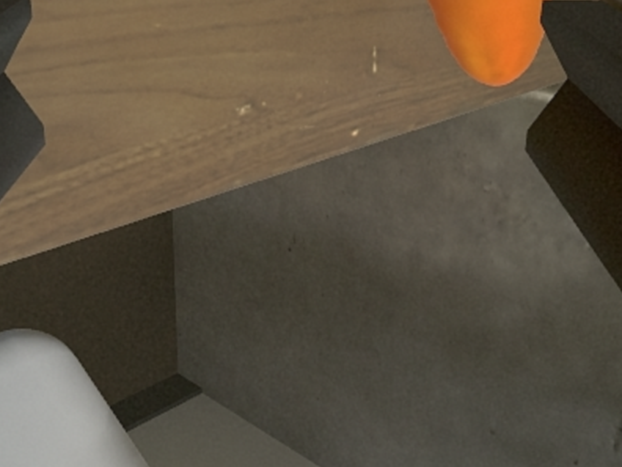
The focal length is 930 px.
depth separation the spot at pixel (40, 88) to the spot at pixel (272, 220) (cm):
104.8
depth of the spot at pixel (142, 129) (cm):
36.0
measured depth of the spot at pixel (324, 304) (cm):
134.2
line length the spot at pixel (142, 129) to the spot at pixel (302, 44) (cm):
9.1
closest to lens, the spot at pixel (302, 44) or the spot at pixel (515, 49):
spot at pixel (515, 49)
